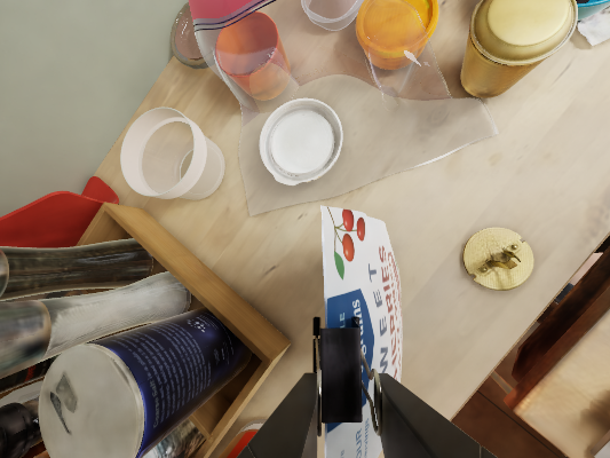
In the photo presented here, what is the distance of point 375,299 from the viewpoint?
133mm

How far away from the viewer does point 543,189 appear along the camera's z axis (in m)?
0.233

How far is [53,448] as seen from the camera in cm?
17.7

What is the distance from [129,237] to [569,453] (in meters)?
0.551

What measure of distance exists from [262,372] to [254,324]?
0.159ft

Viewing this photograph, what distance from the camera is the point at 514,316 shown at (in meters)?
0.231

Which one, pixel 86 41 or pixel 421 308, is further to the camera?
pixel 86 41

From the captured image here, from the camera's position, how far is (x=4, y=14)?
250 mm

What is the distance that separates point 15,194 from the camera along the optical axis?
33.7 cm

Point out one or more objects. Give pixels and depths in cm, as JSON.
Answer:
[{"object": "frosted round tub", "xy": [188, 159], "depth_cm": 34.8}, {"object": "dark blue salt canister", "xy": [171, 387], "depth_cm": 18.2}, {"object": "white lid", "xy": [306, 149], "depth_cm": 28.7}, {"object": "gold cup", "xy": [488, 78], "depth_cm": 21.9}]

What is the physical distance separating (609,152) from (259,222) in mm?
347

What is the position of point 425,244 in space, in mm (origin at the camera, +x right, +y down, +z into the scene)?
(123, 16, 258)

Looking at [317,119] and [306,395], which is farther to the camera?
[317,119]

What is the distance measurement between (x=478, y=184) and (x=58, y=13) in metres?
0.453

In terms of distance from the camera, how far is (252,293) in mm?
308

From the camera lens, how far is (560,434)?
0.253m

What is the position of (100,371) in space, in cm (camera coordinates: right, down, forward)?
(-12.5, 8.8, 16.7)

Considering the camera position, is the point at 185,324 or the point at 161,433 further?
the point at 185,324
